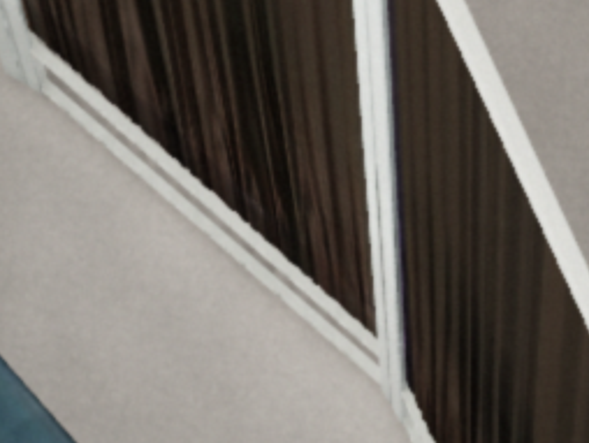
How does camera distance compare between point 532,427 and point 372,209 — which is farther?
point 372,209

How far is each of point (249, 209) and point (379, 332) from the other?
0.608ft

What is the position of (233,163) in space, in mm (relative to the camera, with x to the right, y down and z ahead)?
(-61, -58, 4723)

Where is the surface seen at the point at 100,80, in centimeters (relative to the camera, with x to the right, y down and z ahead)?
(-20.0, -14.6, 488.9)

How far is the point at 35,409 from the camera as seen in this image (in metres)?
4.305

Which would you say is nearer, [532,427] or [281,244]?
[532,427]

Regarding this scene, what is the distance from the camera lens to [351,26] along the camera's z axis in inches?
154.39

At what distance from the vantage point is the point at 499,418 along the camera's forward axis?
13.565ft

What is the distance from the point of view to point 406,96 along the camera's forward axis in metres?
3.838

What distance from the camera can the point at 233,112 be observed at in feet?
14.899

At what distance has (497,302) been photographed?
12.498 feet

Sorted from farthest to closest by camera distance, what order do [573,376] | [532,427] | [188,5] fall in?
[188,5]
[532,427]
[573,376]

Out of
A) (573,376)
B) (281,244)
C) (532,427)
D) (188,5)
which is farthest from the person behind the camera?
(281,244)

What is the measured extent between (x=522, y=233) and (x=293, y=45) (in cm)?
70.6

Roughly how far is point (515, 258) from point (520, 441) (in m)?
0.520

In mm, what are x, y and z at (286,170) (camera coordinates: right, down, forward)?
(-8, -49, 4571)

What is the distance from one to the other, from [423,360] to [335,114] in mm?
459

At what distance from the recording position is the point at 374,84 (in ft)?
12.941

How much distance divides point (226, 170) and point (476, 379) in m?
0.659

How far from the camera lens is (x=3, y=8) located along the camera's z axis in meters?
4.907

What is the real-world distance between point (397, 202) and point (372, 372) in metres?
0.814

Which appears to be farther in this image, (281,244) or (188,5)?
(281,244)

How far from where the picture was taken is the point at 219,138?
4.675 metres
